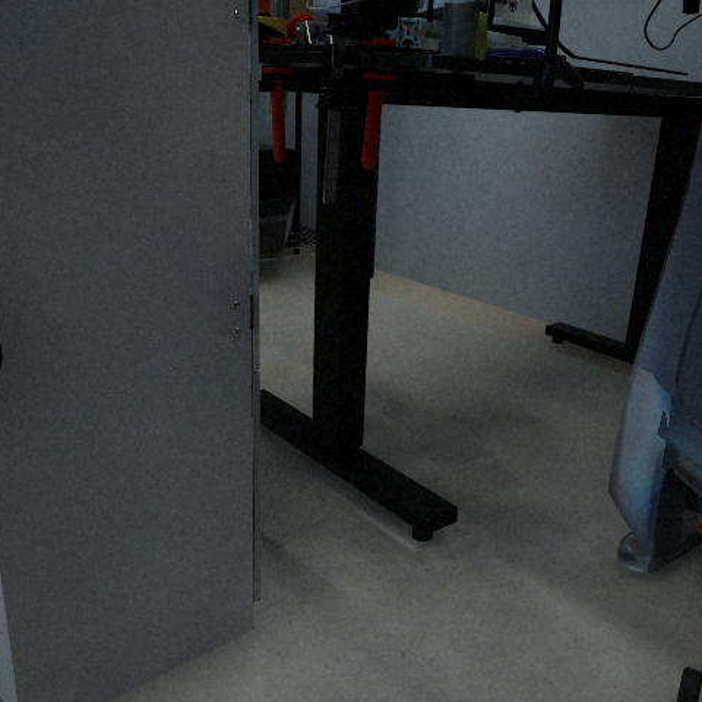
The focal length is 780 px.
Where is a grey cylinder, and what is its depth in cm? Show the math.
Pixel: (462, 16)
Opposite edges: (443, 28), (478, 31)
Size in pixels = sqrt((478 - 443)^2 + (31 - 28)^2) = 35 px
True size ≈ 4.3 cm
Distance = focal length * true size / size in pixels = 780 * 4.3 / 35 = 95.8 cm
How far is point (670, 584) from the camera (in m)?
1.17
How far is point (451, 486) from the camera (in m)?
1.41
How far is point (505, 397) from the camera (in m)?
1.82
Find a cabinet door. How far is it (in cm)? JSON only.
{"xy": [255, 199], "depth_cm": 83.9}
